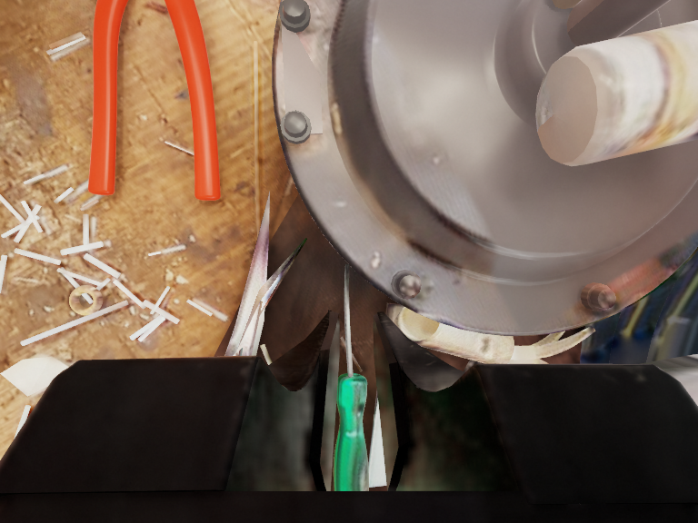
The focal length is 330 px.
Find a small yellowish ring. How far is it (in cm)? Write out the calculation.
Pixel: (80, 308)
Edges: (85, 285), (85, 315)
Size in the image = 315 − 285 = 30 px
Physical size ≈ 1.4 cm
Distance = focal length × physical size / size in the image = 330 × 1.4 / 30 = 15.4 cm
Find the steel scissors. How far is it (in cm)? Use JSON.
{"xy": [252, 335], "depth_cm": 15.7}
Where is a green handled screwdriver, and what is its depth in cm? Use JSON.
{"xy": [354, 387], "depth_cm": 15.8}
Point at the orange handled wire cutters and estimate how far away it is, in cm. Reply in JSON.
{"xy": [201, 111], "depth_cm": 15.5}
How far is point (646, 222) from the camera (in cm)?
11.0
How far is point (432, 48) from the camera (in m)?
0.10
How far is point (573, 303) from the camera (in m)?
0.13
